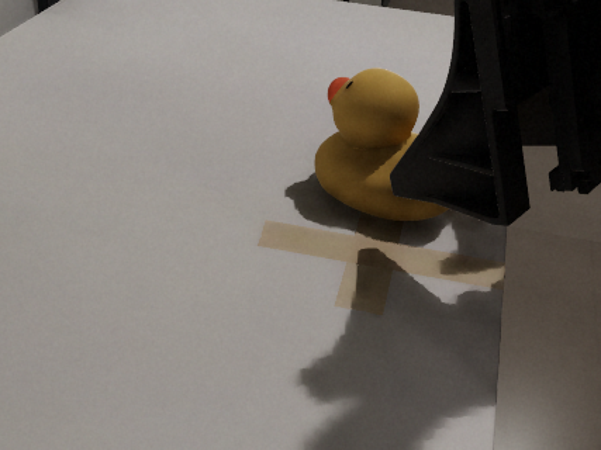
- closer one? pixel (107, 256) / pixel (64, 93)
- pixel (107, 256)
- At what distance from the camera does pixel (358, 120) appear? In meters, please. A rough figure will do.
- 0.43 meters
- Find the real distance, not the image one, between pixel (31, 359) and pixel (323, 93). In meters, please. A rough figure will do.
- 0.31 meters
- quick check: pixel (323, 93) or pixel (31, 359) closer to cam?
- pixel (31, 359)
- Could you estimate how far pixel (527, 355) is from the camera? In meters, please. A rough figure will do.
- 1.49 meters
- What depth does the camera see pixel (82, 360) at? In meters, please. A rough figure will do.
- 0.34 meters
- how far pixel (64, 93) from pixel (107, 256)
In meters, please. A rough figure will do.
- 0.20 meters
